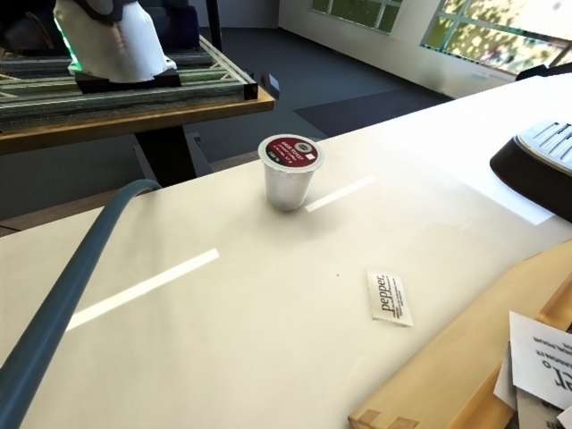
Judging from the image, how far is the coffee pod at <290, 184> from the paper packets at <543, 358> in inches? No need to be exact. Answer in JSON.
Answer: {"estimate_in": 5}
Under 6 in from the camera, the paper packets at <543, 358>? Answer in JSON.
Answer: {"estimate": true}
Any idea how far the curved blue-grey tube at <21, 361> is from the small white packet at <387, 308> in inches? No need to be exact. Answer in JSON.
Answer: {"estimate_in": 6}
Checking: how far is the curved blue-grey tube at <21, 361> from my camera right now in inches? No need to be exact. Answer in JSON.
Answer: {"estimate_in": 2}
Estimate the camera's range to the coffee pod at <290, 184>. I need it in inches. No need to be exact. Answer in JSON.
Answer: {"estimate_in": 6}
